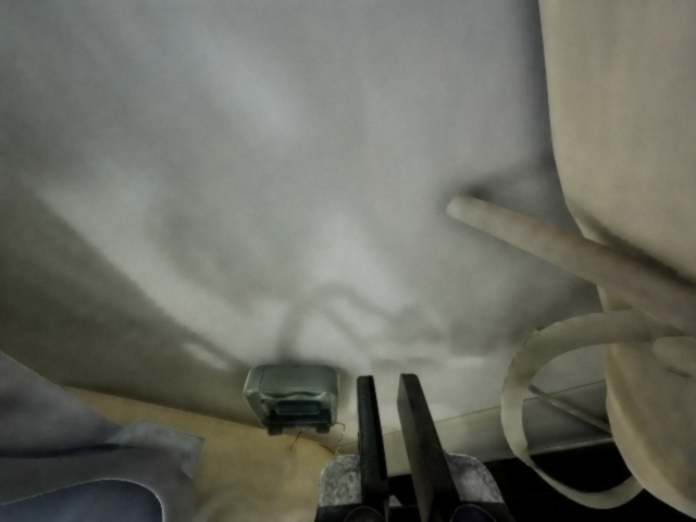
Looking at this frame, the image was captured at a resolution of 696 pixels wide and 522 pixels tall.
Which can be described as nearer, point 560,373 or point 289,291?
point 289,291

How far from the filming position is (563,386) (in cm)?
12.6

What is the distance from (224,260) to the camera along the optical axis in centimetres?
6.1

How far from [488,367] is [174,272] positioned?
14.0 cm

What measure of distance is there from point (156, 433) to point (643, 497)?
216mm

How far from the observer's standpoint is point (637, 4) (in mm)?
18

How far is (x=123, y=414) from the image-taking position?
0.103 m

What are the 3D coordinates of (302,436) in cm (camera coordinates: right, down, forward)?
(-3.7, 14.5, 17.5)

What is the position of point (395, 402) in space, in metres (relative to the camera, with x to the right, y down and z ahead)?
(0.030, 0.090, 0.134)

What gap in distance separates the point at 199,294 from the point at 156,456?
0.053 meters

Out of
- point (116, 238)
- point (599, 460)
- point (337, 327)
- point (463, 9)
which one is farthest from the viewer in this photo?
point (599, 460)

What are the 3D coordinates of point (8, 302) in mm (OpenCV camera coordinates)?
(-110, 14, 69)

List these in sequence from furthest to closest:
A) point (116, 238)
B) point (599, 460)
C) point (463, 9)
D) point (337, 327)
1. point (599, 460)
2. point (337, 327)
3. point (116, 238)
4. point (463, 9)

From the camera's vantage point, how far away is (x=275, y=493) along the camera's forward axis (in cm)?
12.3

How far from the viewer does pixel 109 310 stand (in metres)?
0.073

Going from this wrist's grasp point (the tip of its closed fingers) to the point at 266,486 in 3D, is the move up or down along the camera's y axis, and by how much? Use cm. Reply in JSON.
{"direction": "down", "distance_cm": 7.4}

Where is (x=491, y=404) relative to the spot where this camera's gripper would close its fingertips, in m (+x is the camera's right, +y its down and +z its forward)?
(0.078, 0.039, 0.050)

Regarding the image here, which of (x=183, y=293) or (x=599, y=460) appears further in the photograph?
(x=599, y=460)

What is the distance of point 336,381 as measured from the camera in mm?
98

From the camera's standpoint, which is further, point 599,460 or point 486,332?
point 599,460

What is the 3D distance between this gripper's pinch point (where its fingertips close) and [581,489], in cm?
12.6

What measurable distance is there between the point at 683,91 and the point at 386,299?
6.4 cm

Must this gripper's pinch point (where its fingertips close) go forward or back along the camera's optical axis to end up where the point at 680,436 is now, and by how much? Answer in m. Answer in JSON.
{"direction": "back", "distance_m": 0.044}

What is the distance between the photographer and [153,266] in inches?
2.43

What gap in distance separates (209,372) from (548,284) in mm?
145

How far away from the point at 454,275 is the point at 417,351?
0.046 metres

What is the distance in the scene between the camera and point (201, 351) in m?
0.091
